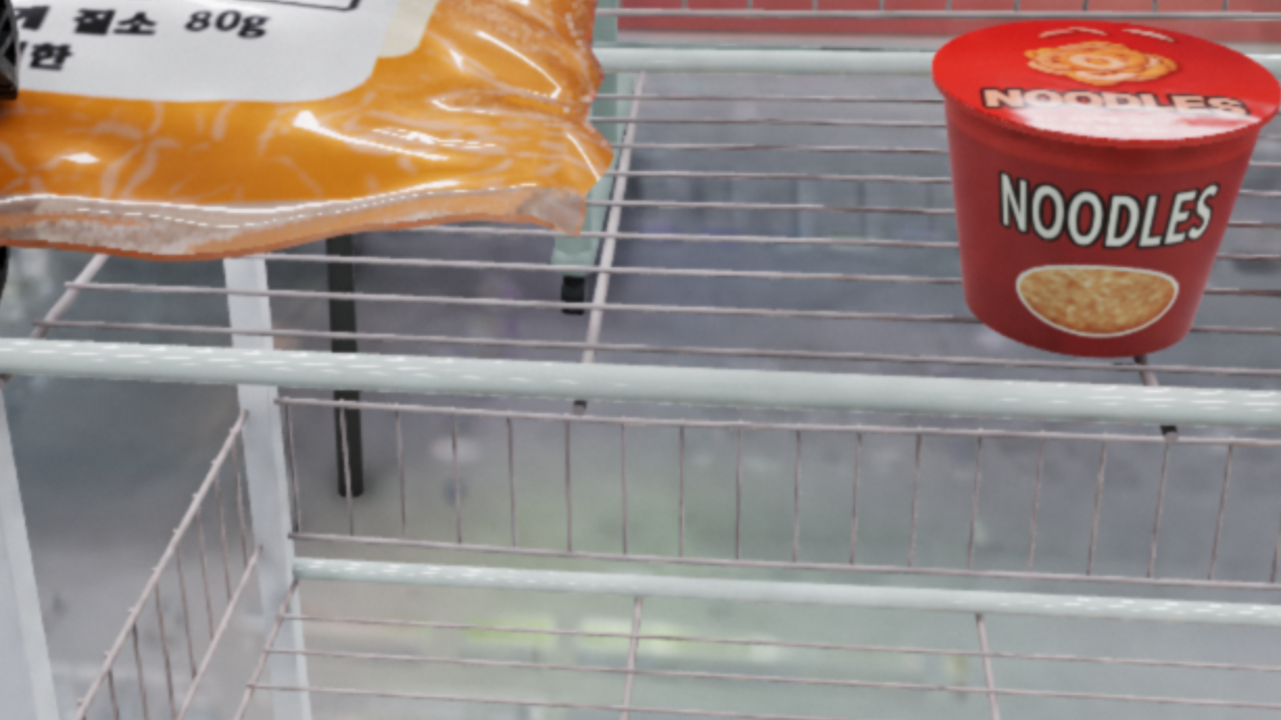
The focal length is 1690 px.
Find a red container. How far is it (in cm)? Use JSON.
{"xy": [1085, 172], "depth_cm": 44.3}
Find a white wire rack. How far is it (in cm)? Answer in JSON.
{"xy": [21, 650], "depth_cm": 52.2}
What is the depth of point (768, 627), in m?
1.254
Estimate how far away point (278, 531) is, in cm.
79.9
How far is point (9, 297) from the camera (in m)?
1.749
